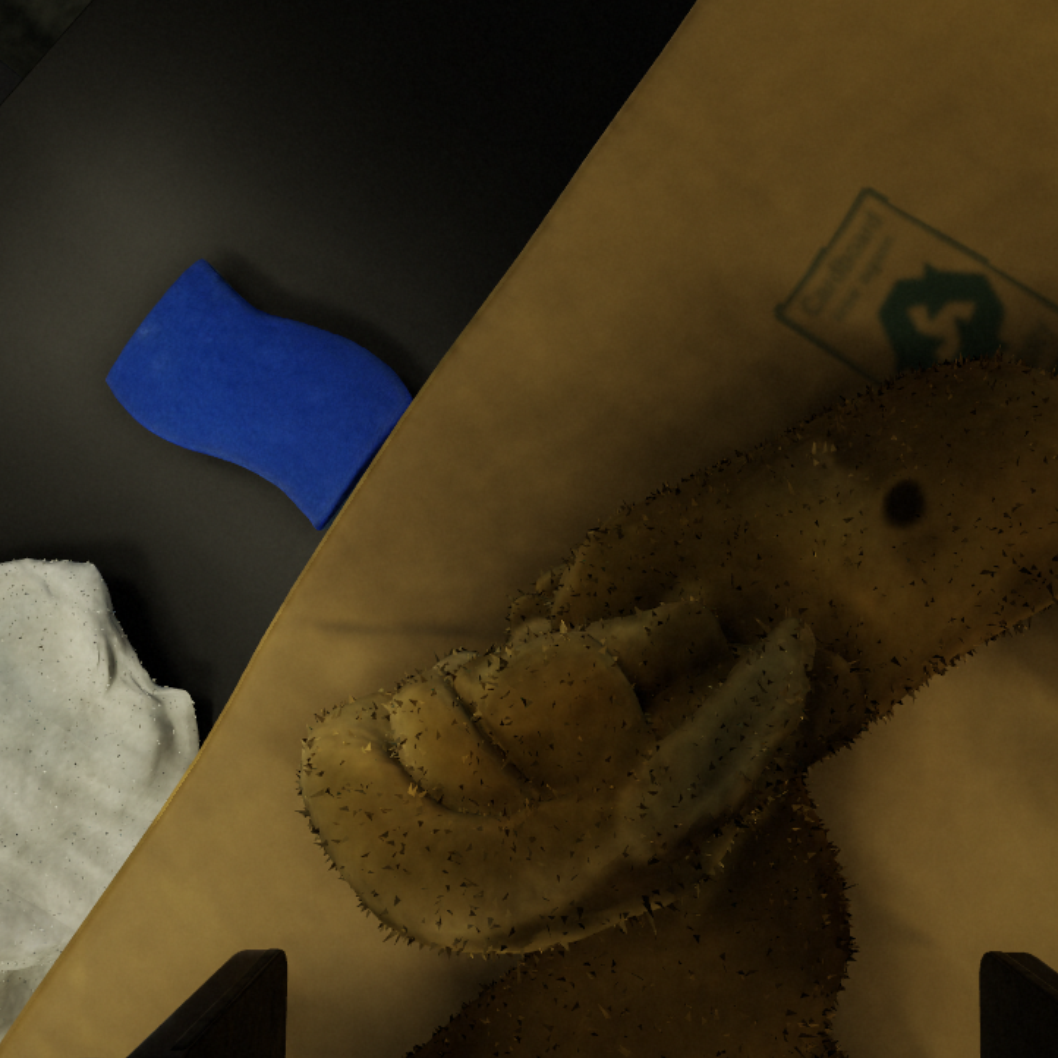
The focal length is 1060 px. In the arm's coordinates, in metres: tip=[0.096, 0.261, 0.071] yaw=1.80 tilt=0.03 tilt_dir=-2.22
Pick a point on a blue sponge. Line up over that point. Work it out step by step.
Blue sponge: pixel (224, 384)
Spot straight below the gripper: (626, 937)
Error right in the image: about -0.154 m
Error up in the image: about 0.149 m
Image right, in the arm's axes = (cos(yaw), sin(yaw)) = (cos(1.80), sin(1.80)) = (-0.227, 0.974)
Image up, in the arm's axes = (-sin(yaw), cos(yaw)) = (-0.974, -0.227)
Move = error right * image right + error up * image up = -0.154 * (-0.227, 0.974) + 0.149 * (-0.974, -0.227) = (-0.110, -0.184) m
Goal = tip + move = (0.096, 0.261) + (-0.110, -0.184) = (-0.014, 0.077) m
Length of the move = sqrt((-0.110)^2 + (-0.184)^2) = 0.214 m
Already lined up (within 0.02 m)? 0.214 >= 0.02, so no
